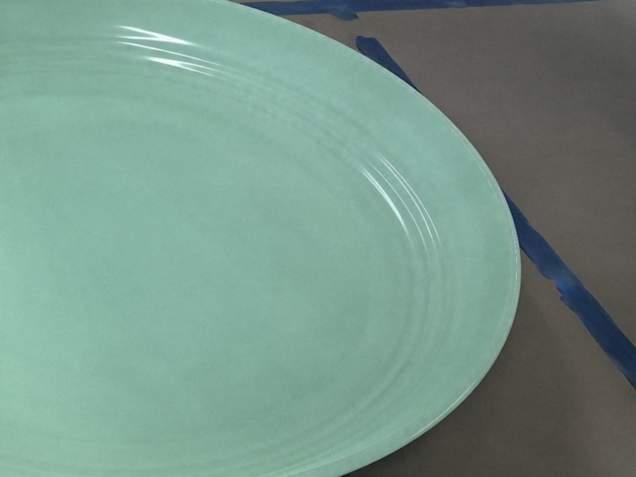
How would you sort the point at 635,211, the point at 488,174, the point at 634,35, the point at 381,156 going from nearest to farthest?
the point at 488,174 < the point at 381,156 < the point at 635,211 < the point at 634,35

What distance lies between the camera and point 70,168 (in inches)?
12.25

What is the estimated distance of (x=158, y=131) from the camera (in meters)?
0.334

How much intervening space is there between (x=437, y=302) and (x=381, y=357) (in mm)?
24

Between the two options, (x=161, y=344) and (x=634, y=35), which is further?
(x=634, y=35)

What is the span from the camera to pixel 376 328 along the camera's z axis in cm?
28.7

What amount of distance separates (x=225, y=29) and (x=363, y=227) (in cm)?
8.4

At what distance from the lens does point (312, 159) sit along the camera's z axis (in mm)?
339

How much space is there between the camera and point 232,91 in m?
0.354

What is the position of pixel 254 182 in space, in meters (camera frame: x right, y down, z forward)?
(-0.018, -0.016, 0.324)

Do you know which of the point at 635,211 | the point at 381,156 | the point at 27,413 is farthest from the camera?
the point at 635,211

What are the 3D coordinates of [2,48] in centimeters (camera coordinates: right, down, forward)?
(-9.3, -5.6, 34.2)

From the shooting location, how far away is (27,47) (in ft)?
1.134

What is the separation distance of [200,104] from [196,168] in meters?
0.034

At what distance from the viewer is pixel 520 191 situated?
36.2 cm

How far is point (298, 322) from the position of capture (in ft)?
0.928

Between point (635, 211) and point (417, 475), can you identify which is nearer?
point (417, 475)

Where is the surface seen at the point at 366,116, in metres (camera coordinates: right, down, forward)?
(0.014, -0.036, 0.344)

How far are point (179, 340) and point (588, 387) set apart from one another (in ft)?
0.350

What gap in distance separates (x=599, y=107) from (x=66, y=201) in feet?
0.670

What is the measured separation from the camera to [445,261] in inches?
11.96

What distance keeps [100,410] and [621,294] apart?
158 millimetres
